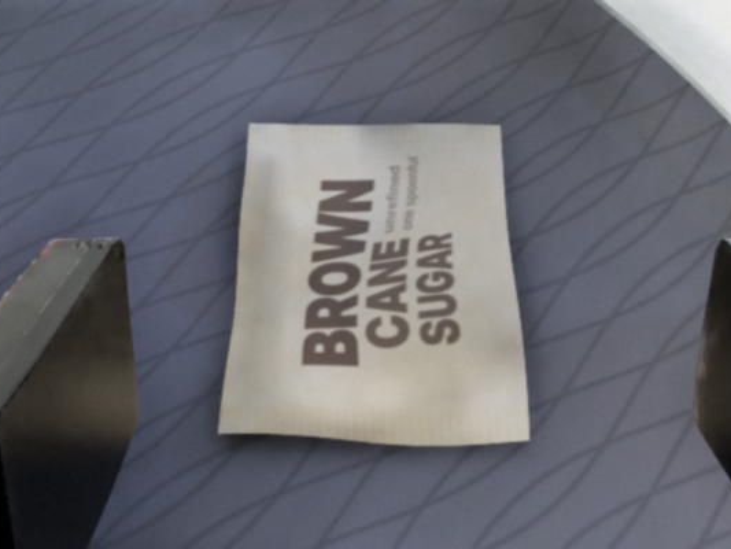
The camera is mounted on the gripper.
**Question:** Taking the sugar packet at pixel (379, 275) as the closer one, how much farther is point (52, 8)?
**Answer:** around 3.0 centimeters

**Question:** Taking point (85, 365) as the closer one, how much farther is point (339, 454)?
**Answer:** around 7.1 centimeters

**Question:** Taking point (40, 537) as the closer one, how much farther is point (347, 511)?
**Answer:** around 7.8 centimeters

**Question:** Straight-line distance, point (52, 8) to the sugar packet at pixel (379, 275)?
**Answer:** around 9.0 centimeters

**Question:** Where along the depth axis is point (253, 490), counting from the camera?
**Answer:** around 15.5 centimeters

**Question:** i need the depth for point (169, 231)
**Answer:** around 17.7 centimeters

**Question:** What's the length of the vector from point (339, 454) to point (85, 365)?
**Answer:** around 7.7 centimeters

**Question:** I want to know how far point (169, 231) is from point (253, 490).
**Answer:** around 5.0 centimeters

